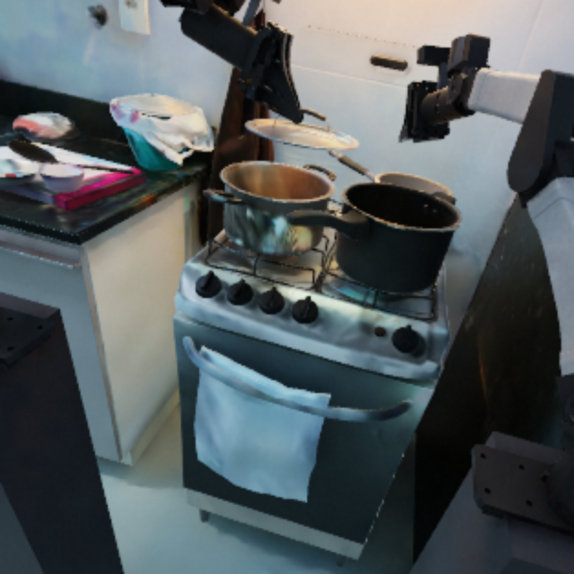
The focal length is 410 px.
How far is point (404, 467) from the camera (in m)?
1.474
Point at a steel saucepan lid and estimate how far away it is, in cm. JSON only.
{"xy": [282, 128], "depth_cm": 64.2}
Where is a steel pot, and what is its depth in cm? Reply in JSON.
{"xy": [273, 192], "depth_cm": 89.2}
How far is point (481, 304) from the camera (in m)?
1.161
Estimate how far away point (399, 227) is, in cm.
62.9
